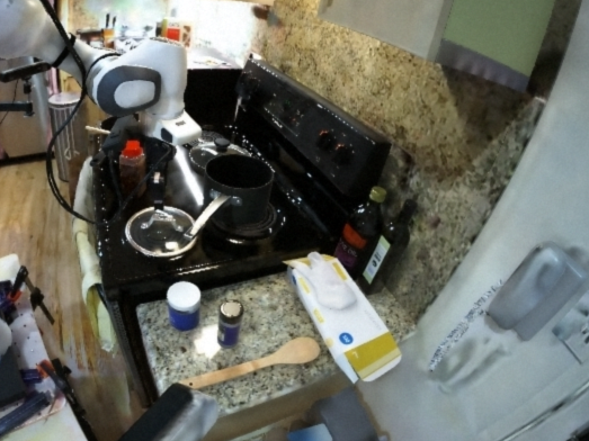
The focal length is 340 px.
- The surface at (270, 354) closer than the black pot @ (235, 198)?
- yes
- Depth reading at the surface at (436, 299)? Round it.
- about 75 centimetres
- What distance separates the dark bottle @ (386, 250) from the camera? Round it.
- about 75 centimetres
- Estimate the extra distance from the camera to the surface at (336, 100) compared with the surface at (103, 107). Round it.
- about 47 centimetres
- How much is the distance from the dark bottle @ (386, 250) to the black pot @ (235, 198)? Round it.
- about 36 centimetres
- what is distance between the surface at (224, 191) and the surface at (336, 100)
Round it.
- about 43 centimetres
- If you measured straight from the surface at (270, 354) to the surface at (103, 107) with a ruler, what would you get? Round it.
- about 55 centimetres
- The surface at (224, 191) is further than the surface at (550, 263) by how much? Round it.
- about 34 centimetres
